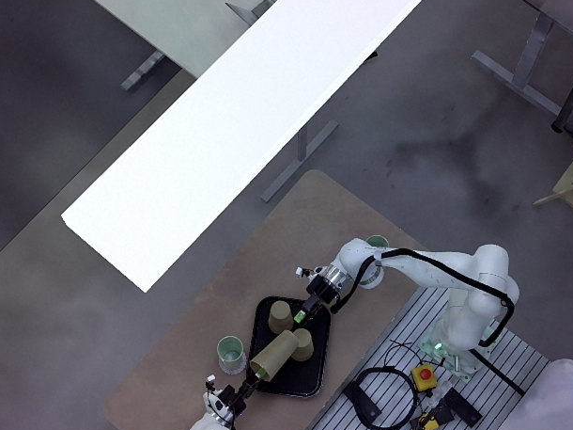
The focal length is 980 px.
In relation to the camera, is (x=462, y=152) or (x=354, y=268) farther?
(x=462, y=152)

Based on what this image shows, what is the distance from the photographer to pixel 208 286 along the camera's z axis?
11.608 ft

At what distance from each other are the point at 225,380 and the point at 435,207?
163.3 centimetres

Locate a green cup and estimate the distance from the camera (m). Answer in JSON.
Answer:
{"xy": [233, 354], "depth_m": 3.438}

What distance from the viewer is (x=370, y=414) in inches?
137.60

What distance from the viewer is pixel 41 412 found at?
4270 millimetres

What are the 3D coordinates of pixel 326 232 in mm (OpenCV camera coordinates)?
(147, 66, 3612)

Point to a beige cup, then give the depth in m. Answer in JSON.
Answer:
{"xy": [286, 342], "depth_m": 3.120}

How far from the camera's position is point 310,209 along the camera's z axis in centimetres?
364.7

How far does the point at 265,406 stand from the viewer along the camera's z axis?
337.8 cm

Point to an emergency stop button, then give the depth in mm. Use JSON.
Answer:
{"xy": [419, 377], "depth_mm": 3500}

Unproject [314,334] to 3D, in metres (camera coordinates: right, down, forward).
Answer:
(0.098, 0.423, 3.468)

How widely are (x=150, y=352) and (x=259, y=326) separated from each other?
0.395 metres

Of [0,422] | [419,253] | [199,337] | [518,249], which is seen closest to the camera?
[419,253]

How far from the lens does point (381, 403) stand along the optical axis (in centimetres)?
353.1

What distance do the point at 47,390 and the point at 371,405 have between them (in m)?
1.577

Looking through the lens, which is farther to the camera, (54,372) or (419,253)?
(54,372)

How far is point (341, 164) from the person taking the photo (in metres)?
4.702

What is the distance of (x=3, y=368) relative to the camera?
434.2 centimetres

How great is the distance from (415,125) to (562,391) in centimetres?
171.5
